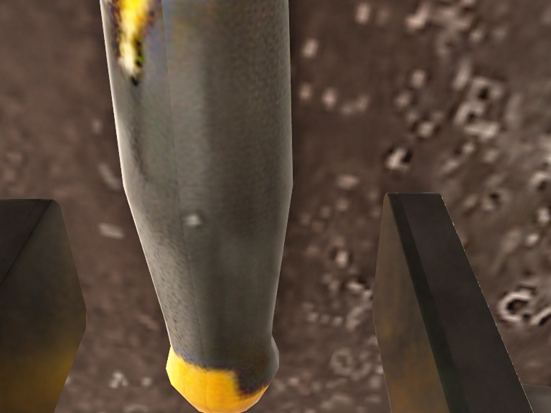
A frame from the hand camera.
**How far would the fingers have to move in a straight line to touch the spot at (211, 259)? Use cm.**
Looks like 0.8cm.

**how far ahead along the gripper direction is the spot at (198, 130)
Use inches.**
I'd say 0.2in.

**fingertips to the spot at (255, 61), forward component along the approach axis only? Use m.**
Roughly 0.009m.

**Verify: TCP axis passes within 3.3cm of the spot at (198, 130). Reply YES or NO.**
YES

